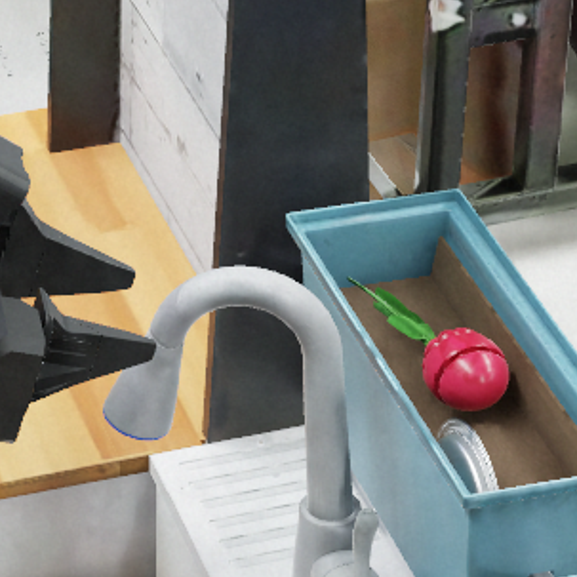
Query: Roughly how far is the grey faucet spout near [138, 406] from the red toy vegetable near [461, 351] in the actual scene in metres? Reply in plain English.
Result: Somewhere around 0.17m.
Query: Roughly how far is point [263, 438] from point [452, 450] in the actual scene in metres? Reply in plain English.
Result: Somewhere around 0.26m.
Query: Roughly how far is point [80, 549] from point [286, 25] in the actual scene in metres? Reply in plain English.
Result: Somewhere around 0.35m.
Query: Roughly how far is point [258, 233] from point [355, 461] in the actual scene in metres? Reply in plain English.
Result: Somewhere around 0.14m.
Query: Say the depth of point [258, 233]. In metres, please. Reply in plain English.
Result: That's 1.65m.
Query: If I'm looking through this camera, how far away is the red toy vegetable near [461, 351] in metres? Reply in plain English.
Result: I'd say 1.53m.
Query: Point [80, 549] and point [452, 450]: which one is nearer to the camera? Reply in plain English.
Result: The nearer one is point [452, 450].
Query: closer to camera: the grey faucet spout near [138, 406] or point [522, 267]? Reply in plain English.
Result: The grey faucet spout near [138, 406], I think.
